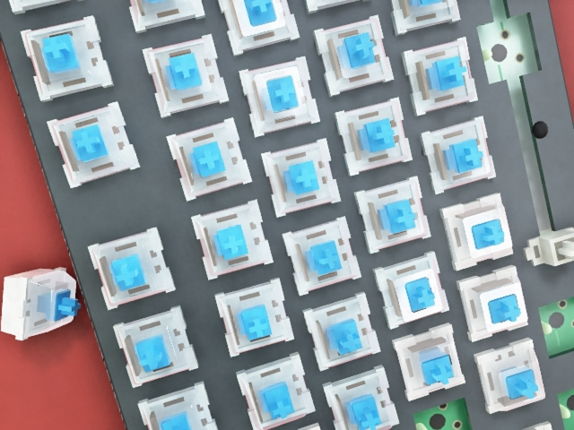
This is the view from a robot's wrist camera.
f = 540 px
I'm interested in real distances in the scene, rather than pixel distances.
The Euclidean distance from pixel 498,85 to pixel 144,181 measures 87 millimeters.
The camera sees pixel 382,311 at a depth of 131 millimeters.
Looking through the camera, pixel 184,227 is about 123 millimeters away.
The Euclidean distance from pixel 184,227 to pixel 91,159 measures 25 millimeters.
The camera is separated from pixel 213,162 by 112 millimeters.
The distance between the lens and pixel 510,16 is 129 millimeters.
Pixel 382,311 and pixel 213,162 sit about 55 millimeters from each other.
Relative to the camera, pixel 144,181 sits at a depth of 121 millimeters.
